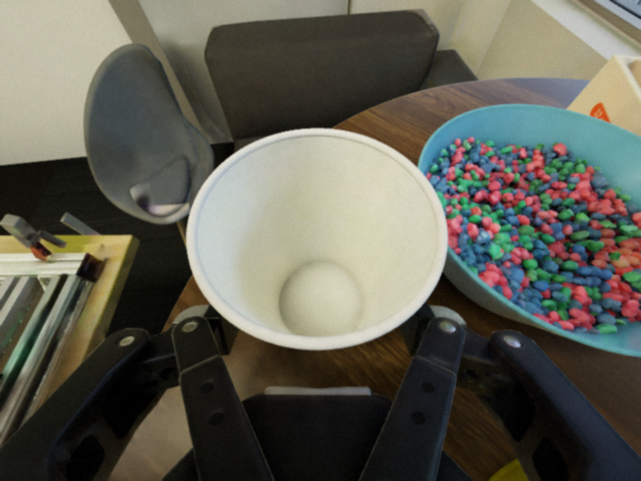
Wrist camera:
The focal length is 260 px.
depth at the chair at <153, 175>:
103 centimeters.
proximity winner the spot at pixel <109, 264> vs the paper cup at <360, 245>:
The paper cup at <360, 245>.
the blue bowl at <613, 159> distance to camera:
18 centimeters.
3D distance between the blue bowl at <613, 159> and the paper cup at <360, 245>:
20 centimeters.
